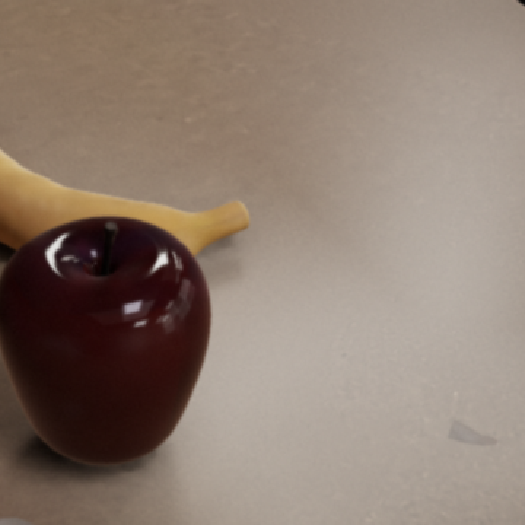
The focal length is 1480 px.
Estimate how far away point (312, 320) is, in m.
0.601
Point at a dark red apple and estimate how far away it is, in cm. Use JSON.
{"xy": [66, 320], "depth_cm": 48.1}
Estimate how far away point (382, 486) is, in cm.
51.6
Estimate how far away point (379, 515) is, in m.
0.504
